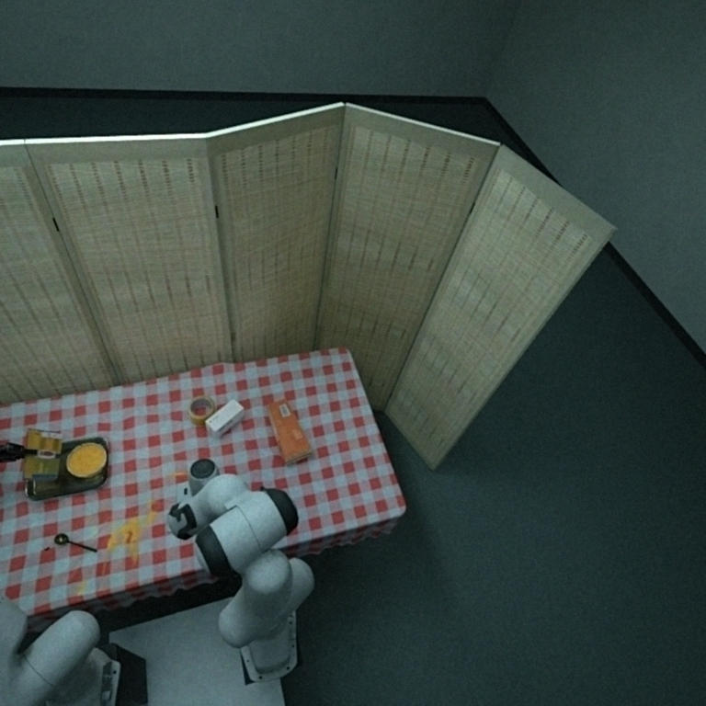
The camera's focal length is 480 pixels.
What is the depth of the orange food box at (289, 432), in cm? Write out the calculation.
Physical size ≈ 24.5 cm
Opposite edges: (278, 400), (298, 459)
Apparent size = √((298 - 278)² + (459 - 400)²) = 62 px
Distance = focal length · physical size / apparent size = 480 · 24.5 / 62 = 189.7 cm
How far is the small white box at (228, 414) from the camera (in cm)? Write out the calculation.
Physical size ≈ 15.2 cm
Opposite edges: (208, 431), (240, 405)
Apparent size = √((240 - 208)² + (431 - 405)²) = 41 px
Distance = focal length · physical size / apparent size = 480 · 15.2 / 41 = 178.0 cm
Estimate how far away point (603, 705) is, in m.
2.16
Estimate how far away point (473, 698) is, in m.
2.10
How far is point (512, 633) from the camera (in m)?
2.28
